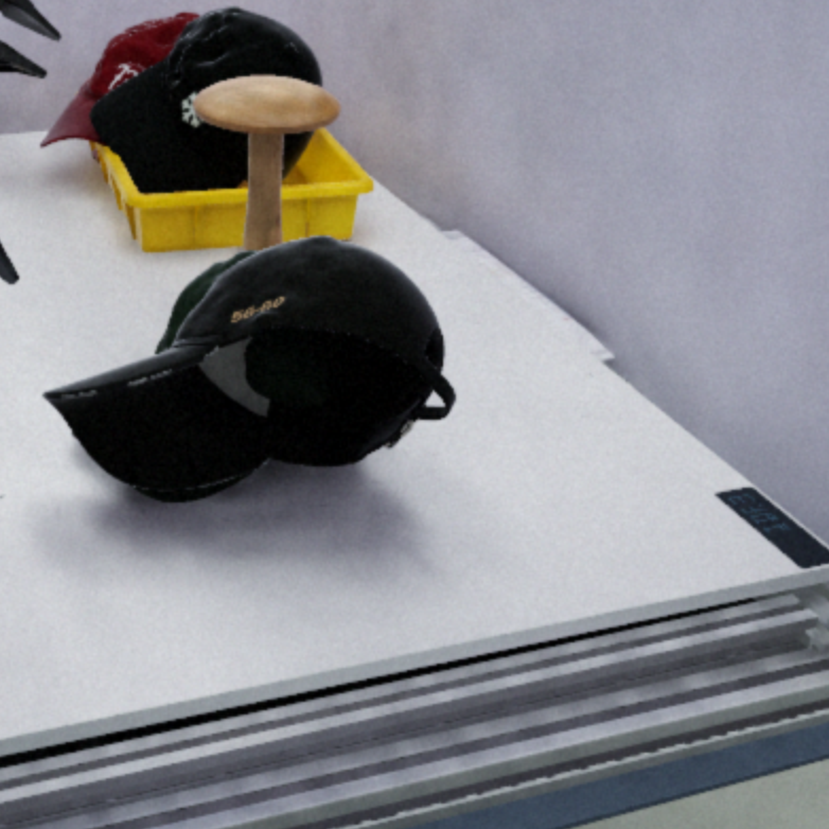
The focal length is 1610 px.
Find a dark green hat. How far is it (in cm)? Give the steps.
Location: (287, 367)
Edge pixels: (246, 367), (330, 367)
Size in pixels = 330 − 246 = 84 px
Physical size ≈ 6.2 cm
Depth = focal length × physical size ÷ size in pixels = 1610 × 6.2 ÷ 84 = 118.8 cm
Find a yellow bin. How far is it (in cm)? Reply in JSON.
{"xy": [155, 225], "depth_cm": 157.4}
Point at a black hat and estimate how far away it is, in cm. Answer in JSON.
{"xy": [382, 369], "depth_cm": 116.1}
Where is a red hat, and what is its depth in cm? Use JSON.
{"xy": [119, 68], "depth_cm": 173.7}
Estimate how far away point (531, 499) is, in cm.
119.6
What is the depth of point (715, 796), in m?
2.073
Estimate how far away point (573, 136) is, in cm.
144.6
